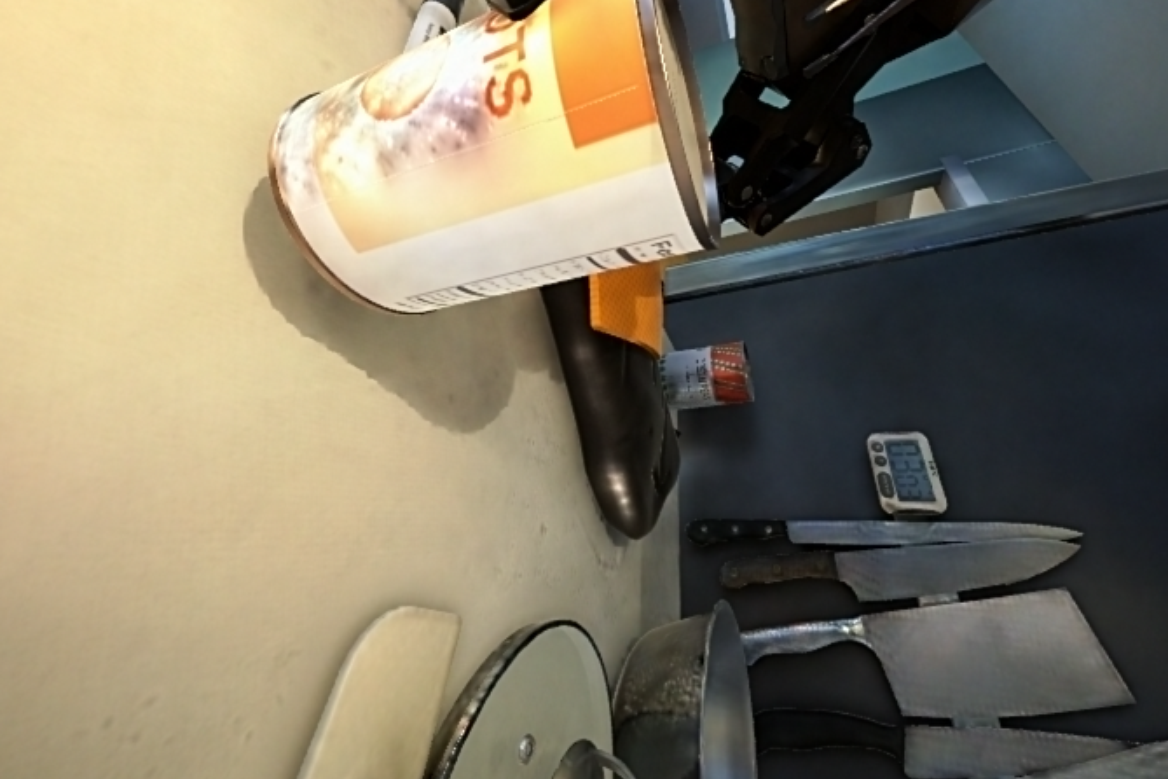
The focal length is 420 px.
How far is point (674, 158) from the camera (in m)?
0.087
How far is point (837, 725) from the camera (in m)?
0.371
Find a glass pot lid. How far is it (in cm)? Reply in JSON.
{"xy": [533, 734], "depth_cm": 18.5}
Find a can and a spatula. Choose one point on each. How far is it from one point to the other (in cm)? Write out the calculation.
Can: pixel (398, 226), depth ≈ 10.8 cm
Spatula: pixel (369, 736), depth ≈ 13.7 cm
Gap in the image plane ≈ 16.0 cm
Depth gap = 13.7 - 10.8 = 2.9 cm
Distance = √(gap in the image plane² + depth gap²) = √(16.0² + 2.9²) = 16.3 cm
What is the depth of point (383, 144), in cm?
10.1
